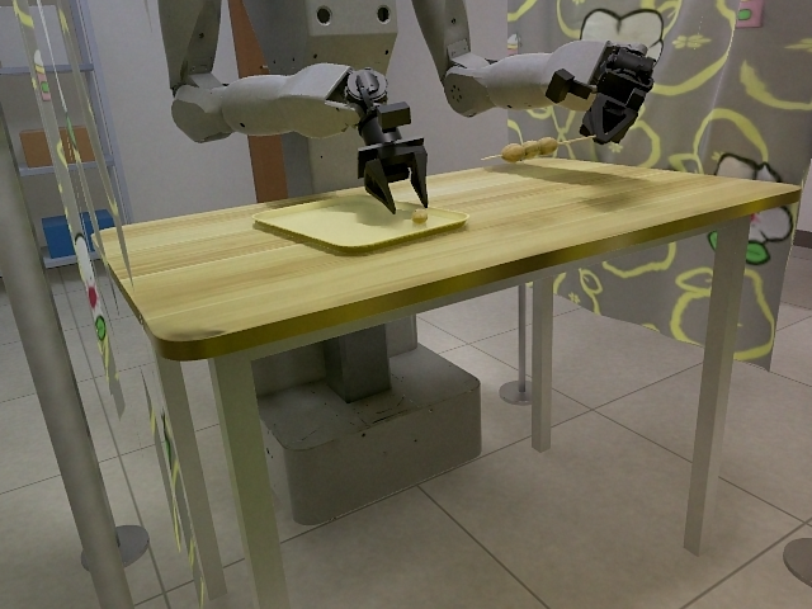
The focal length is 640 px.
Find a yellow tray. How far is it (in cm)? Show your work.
Location: (339, 222)
Endpoints: (280, 232), (462, 212)
Span in the image = √((462 - 280)² + (232 - 212)²) = 183 px
True span ≈ 26.6 cm
Depth = focal length × true span / span in the image = 640 × 26.6 / 183 = 93.0 cm
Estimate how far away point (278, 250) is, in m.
0.852
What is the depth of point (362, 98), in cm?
97.7
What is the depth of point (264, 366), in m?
1.497
